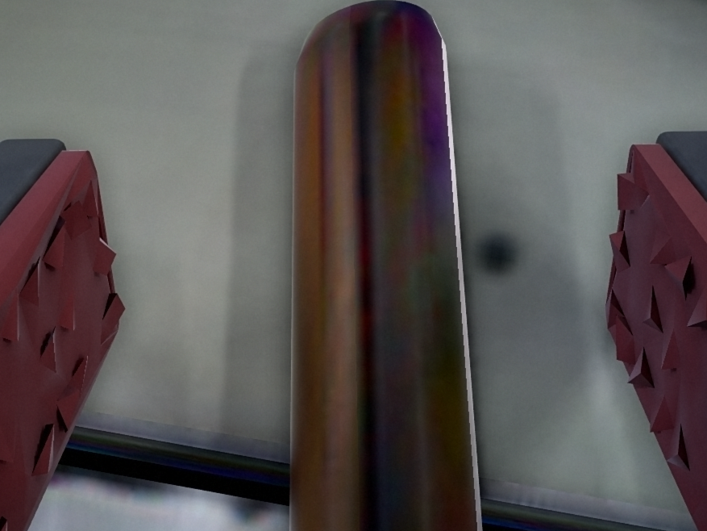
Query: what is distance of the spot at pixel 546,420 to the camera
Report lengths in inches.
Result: 3.1 inches
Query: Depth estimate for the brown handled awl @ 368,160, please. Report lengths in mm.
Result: 74 millimetres
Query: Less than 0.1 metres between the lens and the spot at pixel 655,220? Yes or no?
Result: Yes
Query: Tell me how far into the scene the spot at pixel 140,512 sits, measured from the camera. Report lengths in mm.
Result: 77 millimetres
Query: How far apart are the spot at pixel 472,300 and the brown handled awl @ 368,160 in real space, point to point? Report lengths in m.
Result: 0.018 metres
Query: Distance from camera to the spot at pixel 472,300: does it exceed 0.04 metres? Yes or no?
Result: Yes
